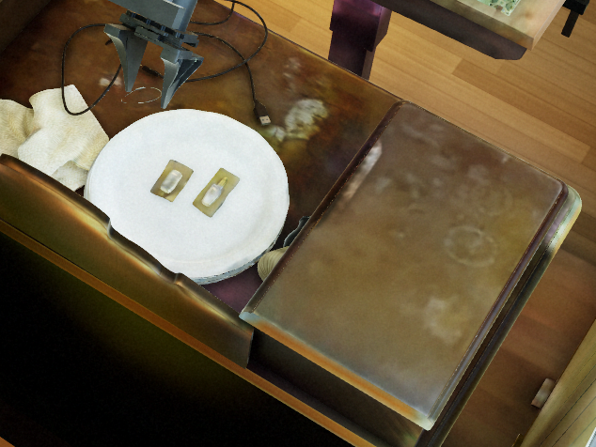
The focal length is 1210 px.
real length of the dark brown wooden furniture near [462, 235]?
About 0.39m
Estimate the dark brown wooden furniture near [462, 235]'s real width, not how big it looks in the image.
About 0.24m
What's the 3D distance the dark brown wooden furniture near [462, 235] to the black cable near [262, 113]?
About 0.36m
